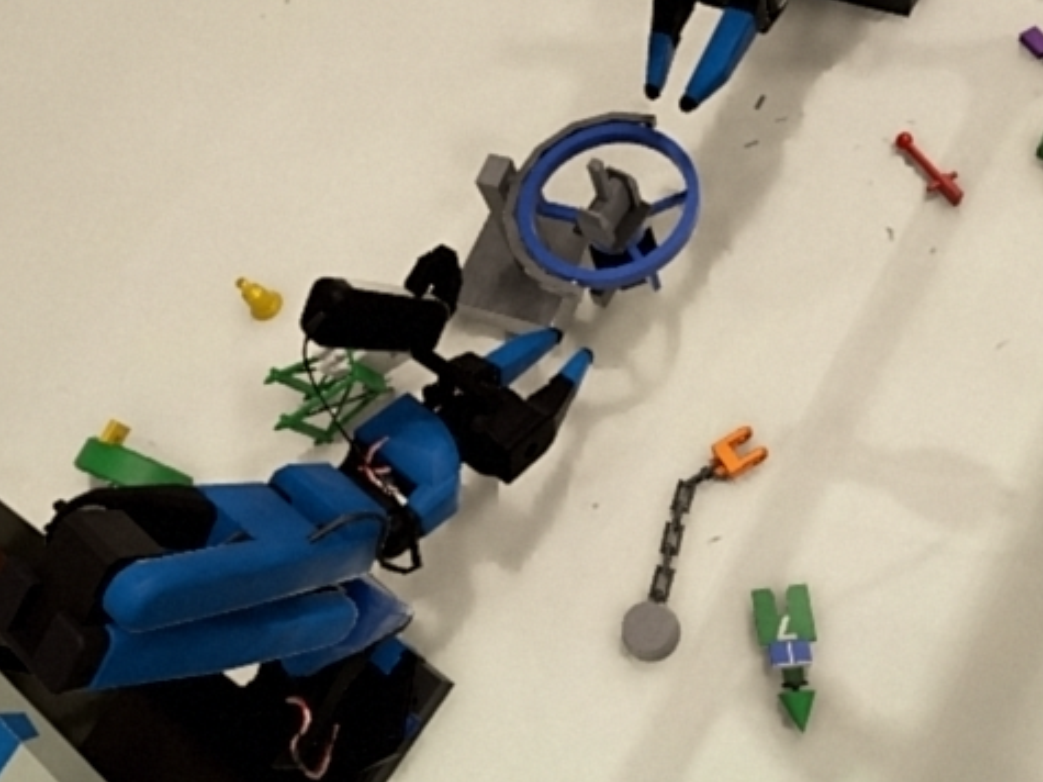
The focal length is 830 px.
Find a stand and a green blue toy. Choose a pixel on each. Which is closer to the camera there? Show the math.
Stand: at (503, 282), depth ≈ 58.1 cm
Green blue toy: at (793, 640), depth ≈ 46.8 cm
Depths: 46.8 < 58.1
Closer to the camera: green blue toy
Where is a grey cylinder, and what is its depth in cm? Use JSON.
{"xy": [657, 622], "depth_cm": 48.0}
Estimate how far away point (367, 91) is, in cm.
71.5
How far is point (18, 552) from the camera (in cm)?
150.4
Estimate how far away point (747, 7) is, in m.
0.43
